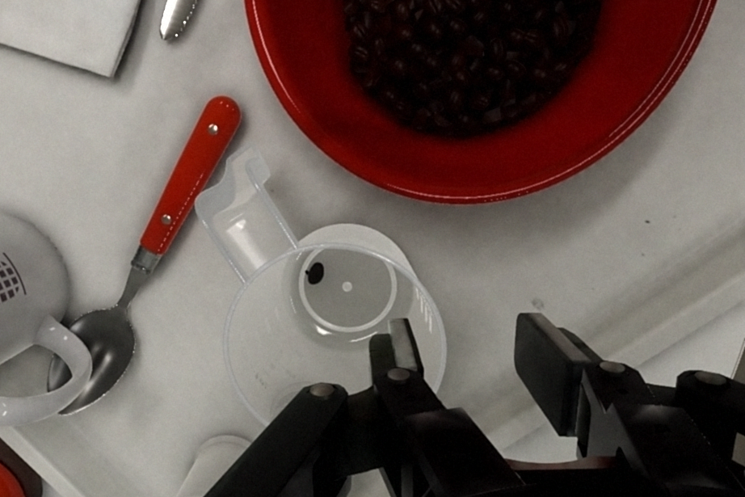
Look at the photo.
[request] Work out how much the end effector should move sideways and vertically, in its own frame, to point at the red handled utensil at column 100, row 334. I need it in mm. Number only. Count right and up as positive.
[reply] -177, -45
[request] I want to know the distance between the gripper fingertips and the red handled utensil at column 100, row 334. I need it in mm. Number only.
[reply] 209
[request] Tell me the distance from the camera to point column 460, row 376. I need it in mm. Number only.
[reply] 268
